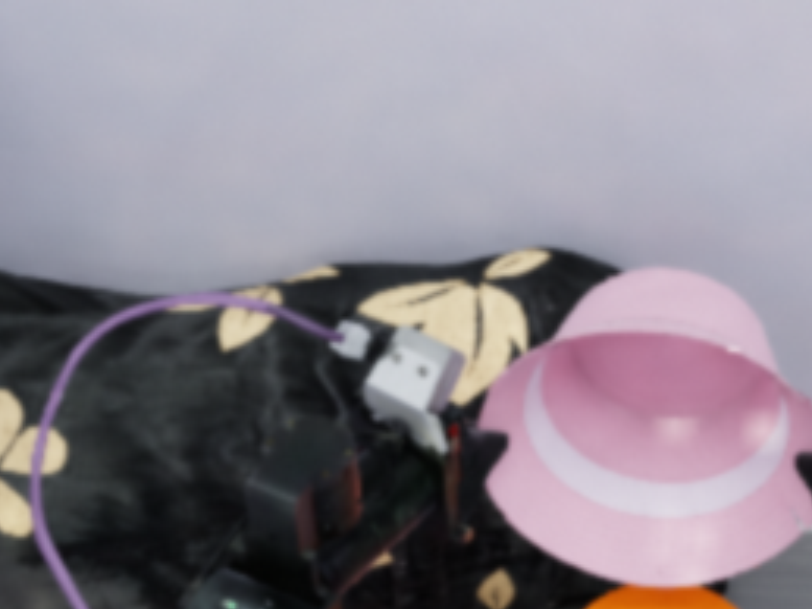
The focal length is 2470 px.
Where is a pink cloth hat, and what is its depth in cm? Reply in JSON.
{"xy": [609, 481], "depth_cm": 175.1}
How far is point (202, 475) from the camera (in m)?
1.94
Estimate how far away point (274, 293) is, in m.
2.01
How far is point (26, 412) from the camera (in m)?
1.94
